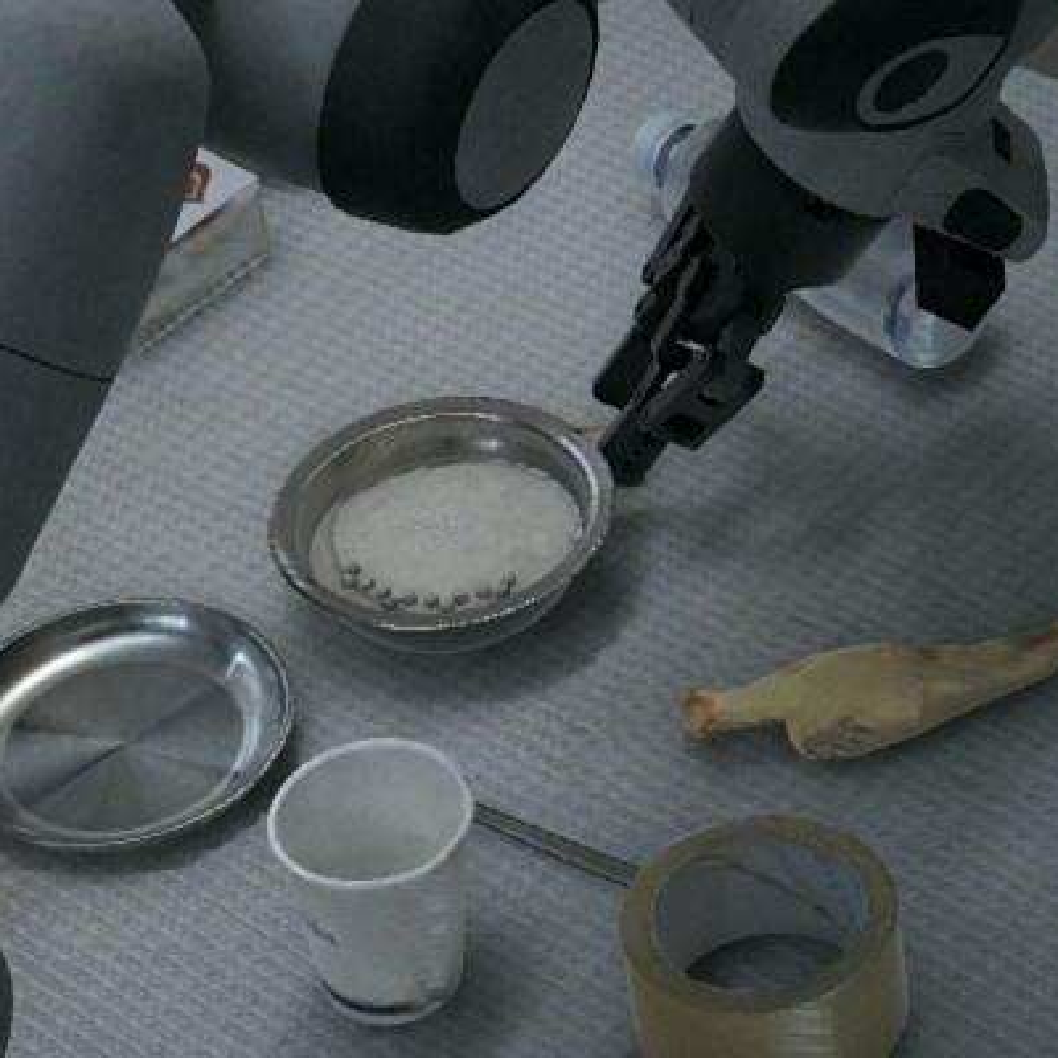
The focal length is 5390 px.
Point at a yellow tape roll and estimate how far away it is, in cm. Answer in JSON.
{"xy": [792, 895], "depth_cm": 197.4}
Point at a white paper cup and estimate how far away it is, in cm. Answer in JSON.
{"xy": [379, 935], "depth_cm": 194.4}
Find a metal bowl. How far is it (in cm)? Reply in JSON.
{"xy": [501, 437], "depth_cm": 217.7}
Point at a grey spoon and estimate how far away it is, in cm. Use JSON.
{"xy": [525, 831], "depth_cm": 203.9}
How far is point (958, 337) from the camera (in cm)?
220.4
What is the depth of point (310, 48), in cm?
155.2
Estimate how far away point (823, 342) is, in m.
2.241
